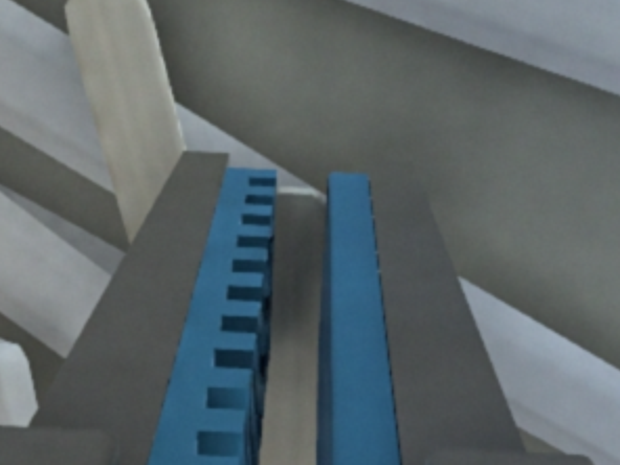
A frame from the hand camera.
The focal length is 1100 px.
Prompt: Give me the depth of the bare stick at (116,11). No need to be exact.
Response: 9 cm from the camera.

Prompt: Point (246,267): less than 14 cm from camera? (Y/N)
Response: Y

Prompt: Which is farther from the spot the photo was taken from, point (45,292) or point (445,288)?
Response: Probably point (45,292).

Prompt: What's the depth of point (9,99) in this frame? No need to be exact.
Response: Maybe 10 cm.

